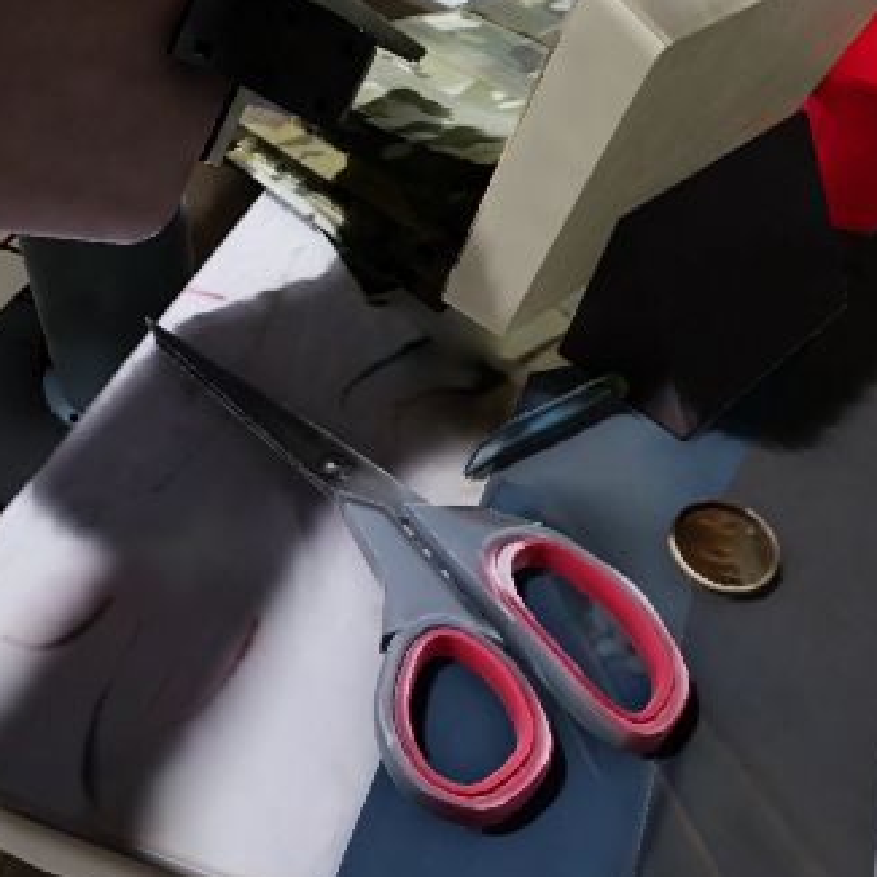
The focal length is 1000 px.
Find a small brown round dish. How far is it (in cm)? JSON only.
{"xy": [749, 547], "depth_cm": 30.0}
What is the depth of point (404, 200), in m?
0.38
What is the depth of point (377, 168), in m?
0.39
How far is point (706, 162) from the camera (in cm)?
34.2
